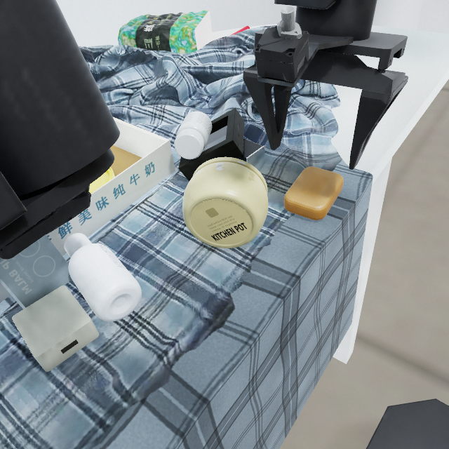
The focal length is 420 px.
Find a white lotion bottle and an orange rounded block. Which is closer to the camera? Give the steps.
White lotion bottle: at (109, 298), depth ≈ 31.1 cm
Orange rounded block: at (305, 201), depth ≈ 39.0 cm
Compare the depths: 31.1 < 39.0
Closer to the camera: white lotion bottle
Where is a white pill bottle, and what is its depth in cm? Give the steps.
Position in the image: (200, 123)
Edge pixels: (179, 128), (206, 142)
Size in pixels = sqrt((206 - 179)^2 + (142 - 128)^2) = 30 px
Actual size ≈ 3.2 cm
Distance = focal length * actual size / size in pixels = 420 * 3.2 / 30 = 44.8 cm
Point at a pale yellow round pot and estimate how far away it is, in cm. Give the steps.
Position in the image: (236, 205)
Edge pixels: (225, 157), (225, 248)
Size in pixels = 248 - 157 = 91 px
Actual size ≈ 8.0 cm
Distance = focal length * actual size / size in pixels = 420 * 8.0 / 91 = 36.9 cm
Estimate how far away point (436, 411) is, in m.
0.73
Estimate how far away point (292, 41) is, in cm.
24.0
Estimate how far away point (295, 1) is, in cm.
29.4
